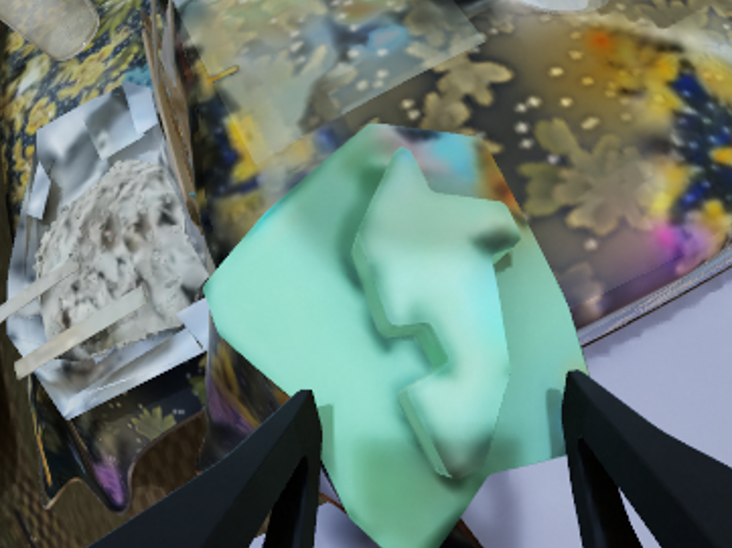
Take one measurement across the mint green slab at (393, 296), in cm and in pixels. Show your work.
True span ≈ 9.9 cm
Edges: (308, 176), (515, 468)
Span in pixels = sqrt((515 - 308)^2 + (468 - 176)^2) = 358 px
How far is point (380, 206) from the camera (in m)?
0.132
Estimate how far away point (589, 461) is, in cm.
10.0
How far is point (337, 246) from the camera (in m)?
0.145
